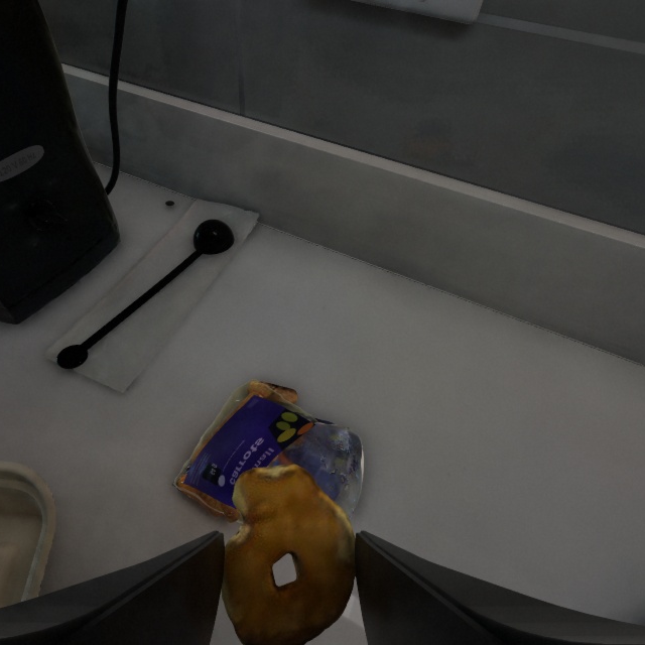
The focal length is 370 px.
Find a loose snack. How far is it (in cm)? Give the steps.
Location: (296, 612)
Edges: (224, 554), (354, 554)
Size in pixels = 354 − 224 = 130 px
Actual size ≈ 3.5 cm
Distance = focal length × actual size ÷ size in pixels = 370 × 3.5 ÷ 130 = 10.0 cm
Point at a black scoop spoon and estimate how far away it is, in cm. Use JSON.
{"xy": [217, 236], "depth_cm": 37.3}
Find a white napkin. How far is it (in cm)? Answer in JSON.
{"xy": [116, 356], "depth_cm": 30.3}
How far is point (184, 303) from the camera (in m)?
0.340
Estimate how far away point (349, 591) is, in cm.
9.6
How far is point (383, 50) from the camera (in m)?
0.265
